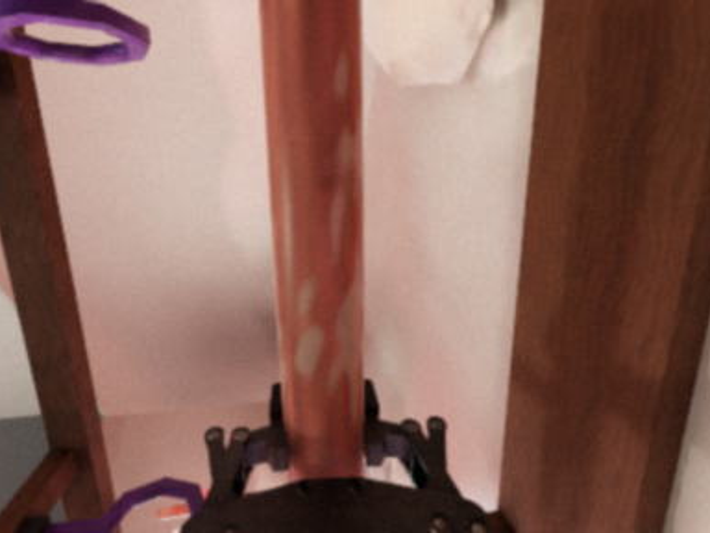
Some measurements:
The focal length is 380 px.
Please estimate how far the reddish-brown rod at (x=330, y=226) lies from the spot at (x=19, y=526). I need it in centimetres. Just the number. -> 17.5
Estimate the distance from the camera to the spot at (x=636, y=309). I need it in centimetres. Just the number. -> 16.8
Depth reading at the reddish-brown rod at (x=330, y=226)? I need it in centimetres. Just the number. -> 12.2
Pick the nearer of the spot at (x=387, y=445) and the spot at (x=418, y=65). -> spot at (x=387, y=445)
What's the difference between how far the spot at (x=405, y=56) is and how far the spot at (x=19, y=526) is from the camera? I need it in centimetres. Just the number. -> 19.4
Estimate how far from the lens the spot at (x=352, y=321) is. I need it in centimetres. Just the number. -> 13.4
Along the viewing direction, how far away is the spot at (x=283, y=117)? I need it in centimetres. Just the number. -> 11.4
